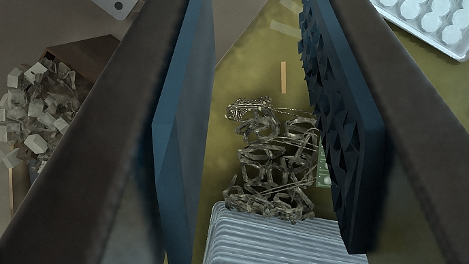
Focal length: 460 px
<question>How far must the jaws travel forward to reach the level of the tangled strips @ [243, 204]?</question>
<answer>120 millimeters</answer>
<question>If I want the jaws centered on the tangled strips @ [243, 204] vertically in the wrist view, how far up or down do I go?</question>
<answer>down 171 millimeters</answer>
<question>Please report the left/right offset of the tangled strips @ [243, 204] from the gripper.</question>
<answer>left 6 millimeters</answer>
